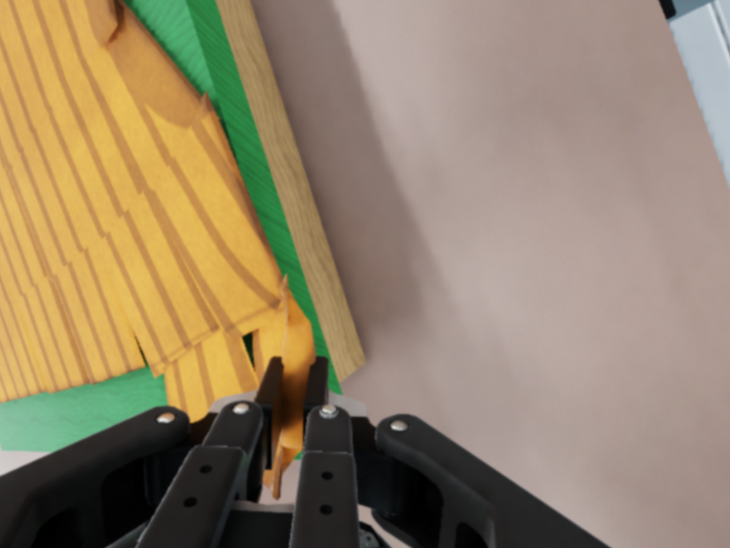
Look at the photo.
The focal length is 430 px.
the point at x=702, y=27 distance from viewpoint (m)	0.167
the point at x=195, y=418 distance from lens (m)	0.219
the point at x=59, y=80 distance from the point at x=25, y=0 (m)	0.054
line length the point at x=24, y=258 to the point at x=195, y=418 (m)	0.209
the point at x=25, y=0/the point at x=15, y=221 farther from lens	point at x=15, y=221
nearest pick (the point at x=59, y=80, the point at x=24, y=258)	point at x=59, y=80
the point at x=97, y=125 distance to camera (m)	0.227
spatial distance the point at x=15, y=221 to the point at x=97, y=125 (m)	0.143
